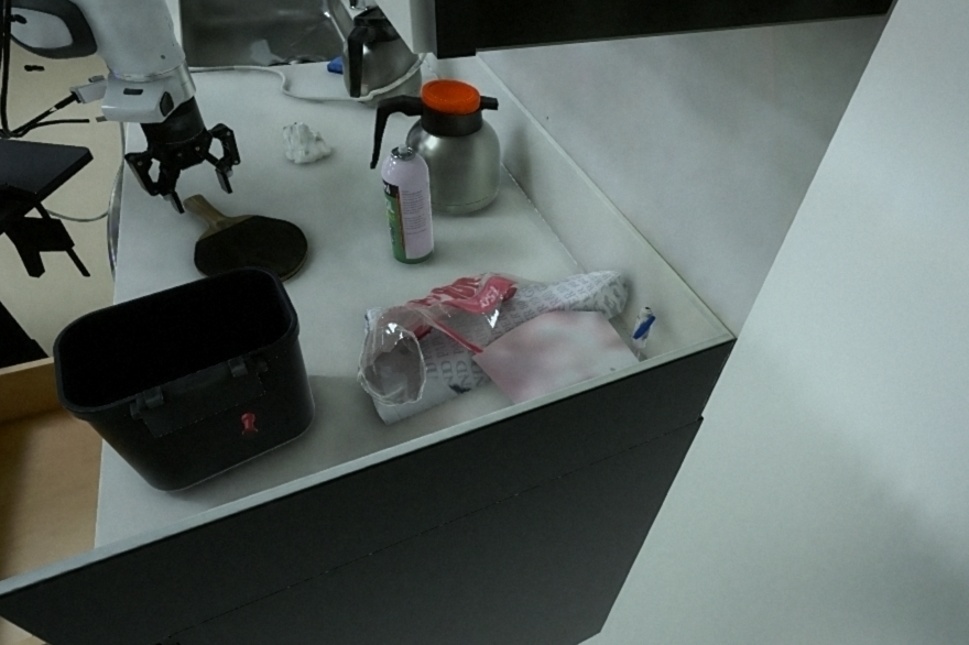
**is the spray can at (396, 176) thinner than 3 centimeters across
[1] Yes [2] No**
2

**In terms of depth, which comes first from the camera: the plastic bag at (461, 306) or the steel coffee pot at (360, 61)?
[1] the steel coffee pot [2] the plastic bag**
2

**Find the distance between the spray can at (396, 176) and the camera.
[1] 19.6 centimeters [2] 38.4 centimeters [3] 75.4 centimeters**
3

